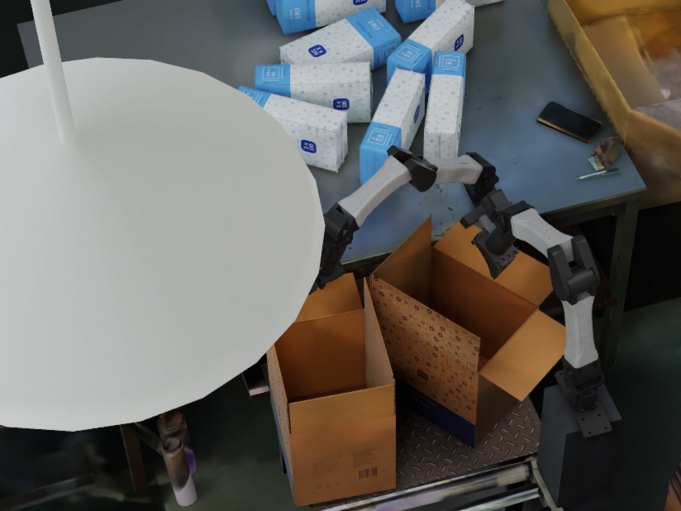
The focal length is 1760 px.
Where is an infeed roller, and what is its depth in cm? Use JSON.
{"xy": [478, 506], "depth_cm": 439.0}
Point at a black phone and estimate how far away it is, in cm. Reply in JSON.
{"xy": [550, 117], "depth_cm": 478.1}
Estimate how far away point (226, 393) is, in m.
5.226
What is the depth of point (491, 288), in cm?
445.3
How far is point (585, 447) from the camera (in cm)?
420.2
